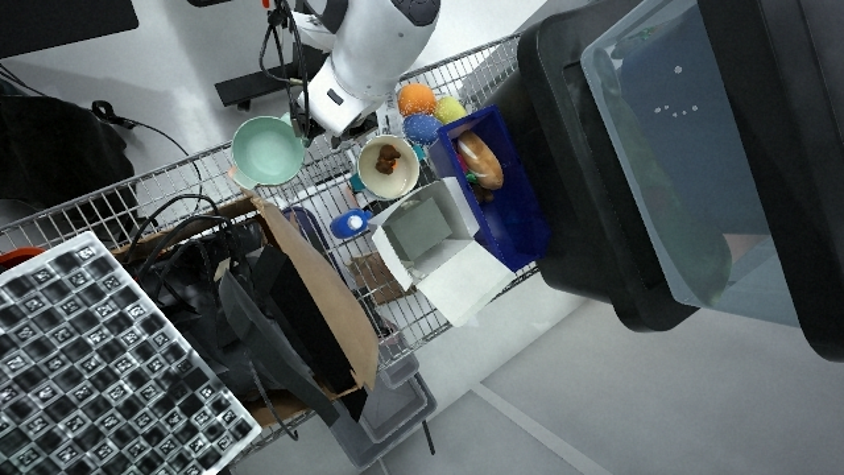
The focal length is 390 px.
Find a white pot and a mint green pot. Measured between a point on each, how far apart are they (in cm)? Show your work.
White pot: at (380, 184), depth ≈ 80.9 cm
Mint green pot: at (269, 147), depth ≈ 71.2 cm
Gap across the image ≈ 20.0 cm
Depth gap = 80.9 − 71.2 = 9.7 cm
Straight-line distance = √(gap across the image² + depth gap²) = √(20.0² + 9.7²) = 22.2 cm
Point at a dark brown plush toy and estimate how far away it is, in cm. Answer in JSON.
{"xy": [387, 161], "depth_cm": 78.7}
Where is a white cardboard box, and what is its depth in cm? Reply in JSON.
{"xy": [431, 242], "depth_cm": 74.4}
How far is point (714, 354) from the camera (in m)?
1.21
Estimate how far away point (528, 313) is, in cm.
178.3
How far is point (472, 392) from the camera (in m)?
1.65
